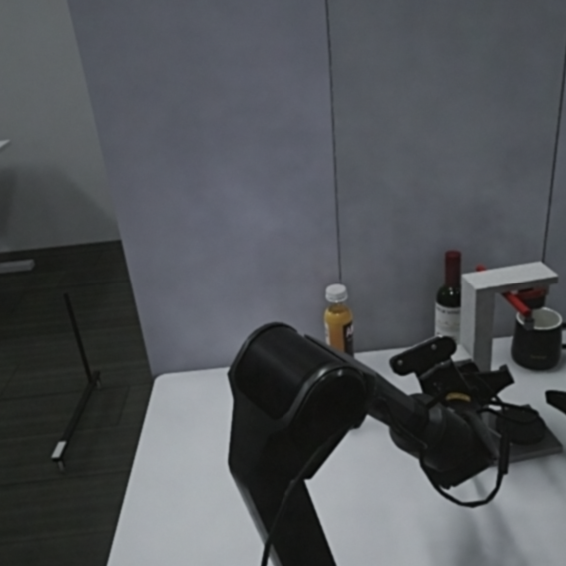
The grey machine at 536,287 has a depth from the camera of 87 centimetres.
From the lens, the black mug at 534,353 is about 116 centimetres away.
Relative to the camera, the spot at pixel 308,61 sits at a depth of 102 centimetres.
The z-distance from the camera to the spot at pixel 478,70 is 104 centimetres.
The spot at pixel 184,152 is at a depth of 109 centimetres.
